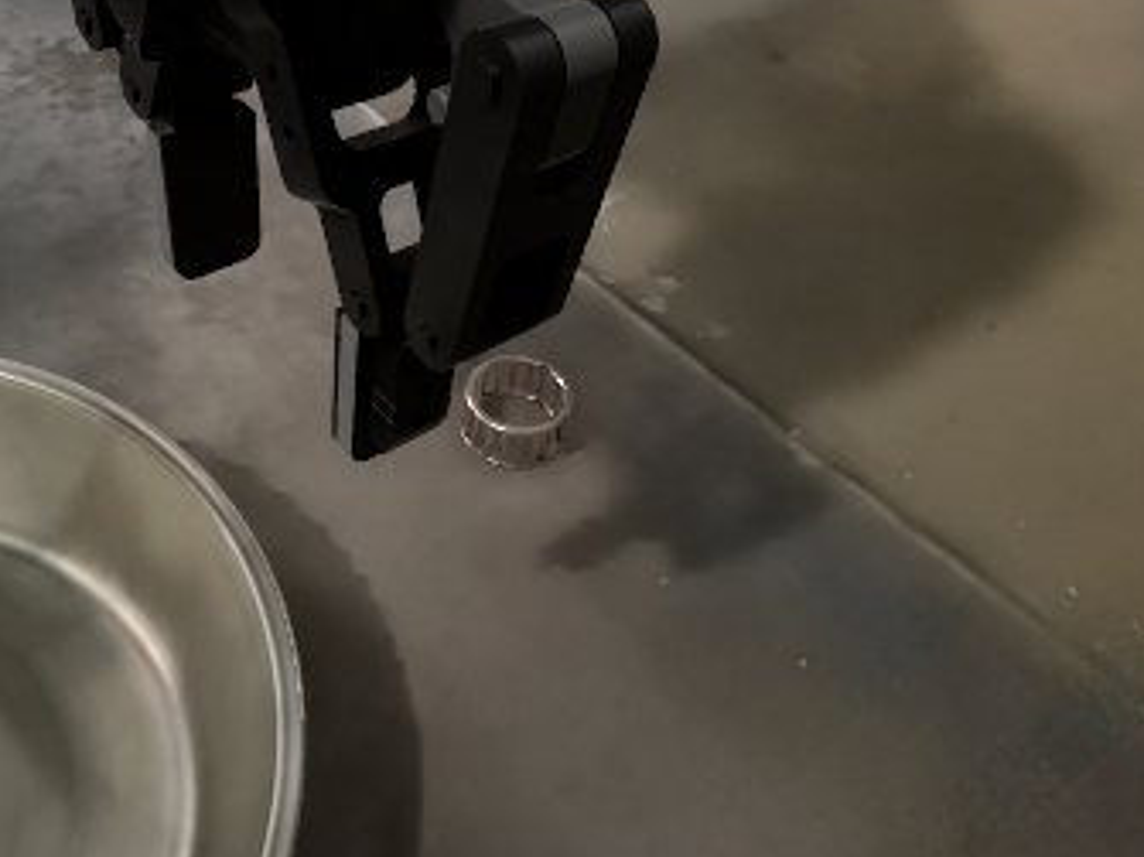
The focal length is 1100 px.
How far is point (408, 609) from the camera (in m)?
0.307
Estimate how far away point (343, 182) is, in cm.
17.0
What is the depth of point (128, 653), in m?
0.286
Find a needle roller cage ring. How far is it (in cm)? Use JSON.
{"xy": [517, 431], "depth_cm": 33.0}
